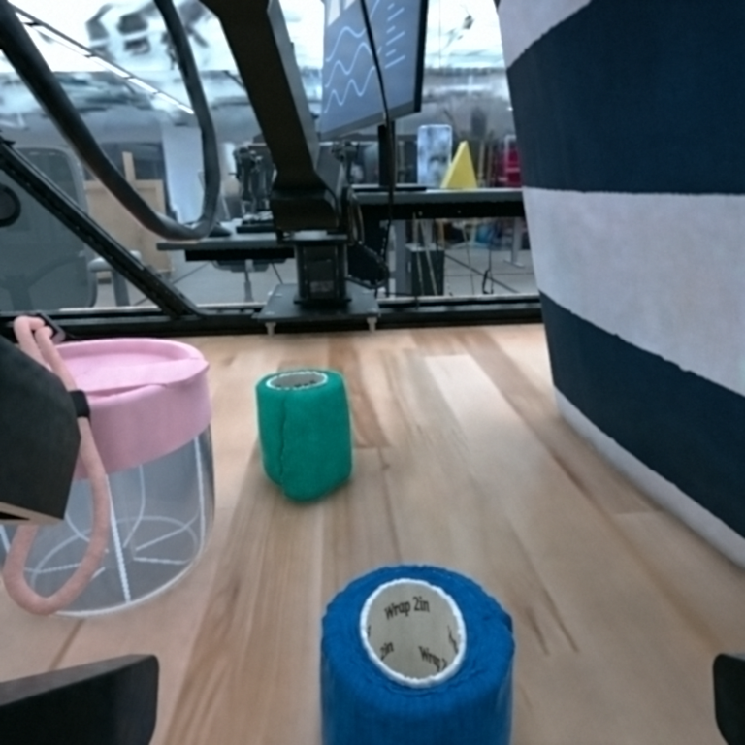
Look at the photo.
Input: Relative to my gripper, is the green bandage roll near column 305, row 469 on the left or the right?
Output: Left
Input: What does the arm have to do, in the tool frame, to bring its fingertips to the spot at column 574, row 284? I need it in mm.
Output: 94 millimetres right / 120 millimetres up / 193 millimetres forward
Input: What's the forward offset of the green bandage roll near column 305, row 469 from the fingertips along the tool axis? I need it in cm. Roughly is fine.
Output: 20 centimetres
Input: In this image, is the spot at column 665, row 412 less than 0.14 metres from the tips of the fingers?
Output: No
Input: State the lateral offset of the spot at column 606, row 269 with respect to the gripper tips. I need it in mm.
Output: 93 millimetres right
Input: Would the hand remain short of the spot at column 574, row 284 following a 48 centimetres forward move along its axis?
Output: No
